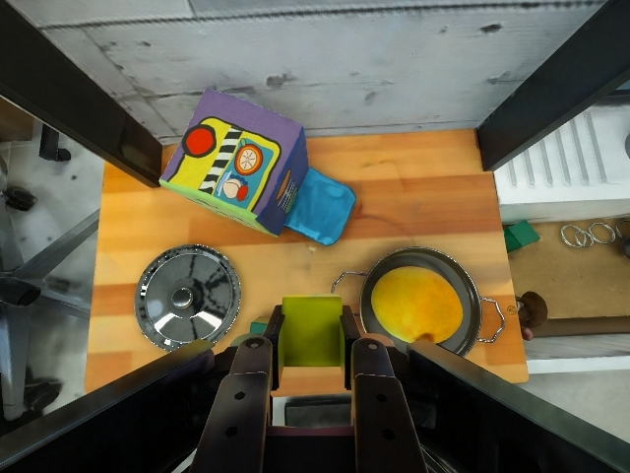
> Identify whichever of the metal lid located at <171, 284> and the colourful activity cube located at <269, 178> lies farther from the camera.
Farther: the metal lid
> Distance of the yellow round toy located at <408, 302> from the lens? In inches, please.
Approximately 6.9 in.
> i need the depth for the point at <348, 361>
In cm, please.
Estimated at 9.4 cm.
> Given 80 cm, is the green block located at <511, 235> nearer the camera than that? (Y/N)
Y
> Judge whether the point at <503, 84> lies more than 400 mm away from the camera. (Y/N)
N
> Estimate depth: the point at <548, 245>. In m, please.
It's 0.340 m away.
